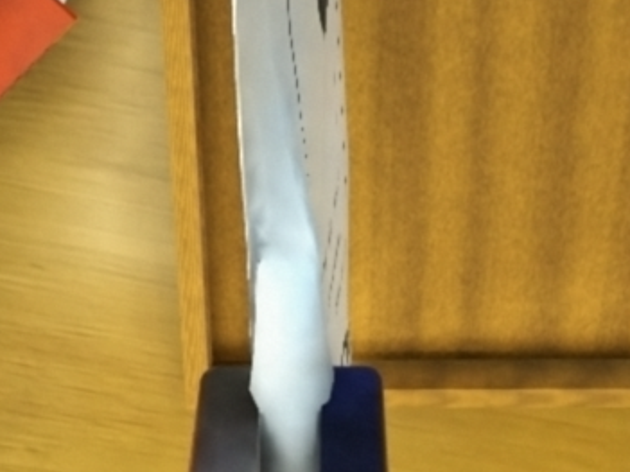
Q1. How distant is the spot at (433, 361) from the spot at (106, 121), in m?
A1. Somewhere around 0.141 m.

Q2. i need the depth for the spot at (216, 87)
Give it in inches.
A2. Approximately 14.2 in.

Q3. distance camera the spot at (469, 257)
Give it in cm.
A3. Somewhere near 39.3 cm.

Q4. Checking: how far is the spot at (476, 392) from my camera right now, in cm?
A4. Maybe 40.1 cm.

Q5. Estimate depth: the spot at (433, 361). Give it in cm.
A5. 41.4 cm or so.

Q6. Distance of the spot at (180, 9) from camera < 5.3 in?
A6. no

